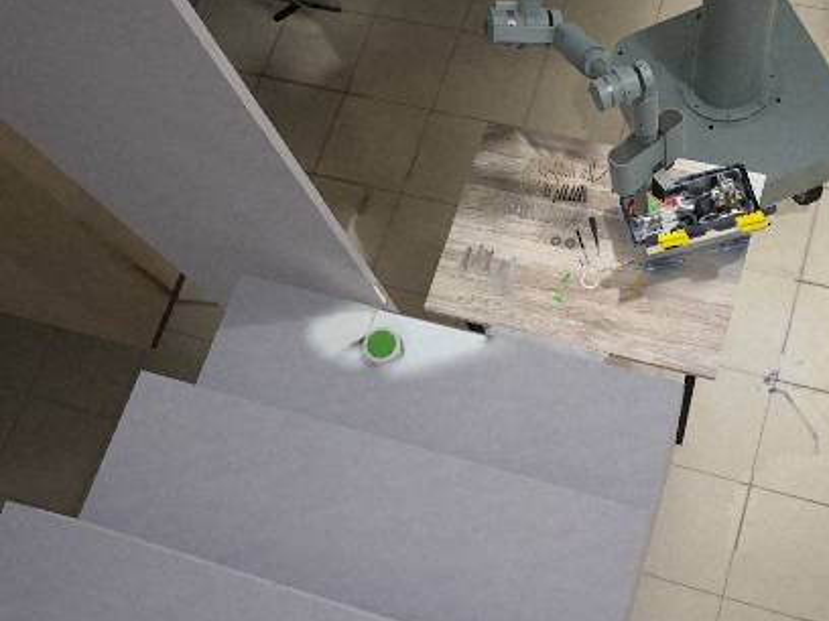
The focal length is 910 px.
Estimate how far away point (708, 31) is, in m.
2.112
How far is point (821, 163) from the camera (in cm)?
228.0
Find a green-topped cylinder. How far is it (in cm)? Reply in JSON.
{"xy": [389, 343], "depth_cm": 170.1}
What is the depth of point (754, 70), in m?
2.209
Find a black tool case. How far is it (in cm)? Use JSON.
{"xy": [669, 240], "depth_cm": 157.5}
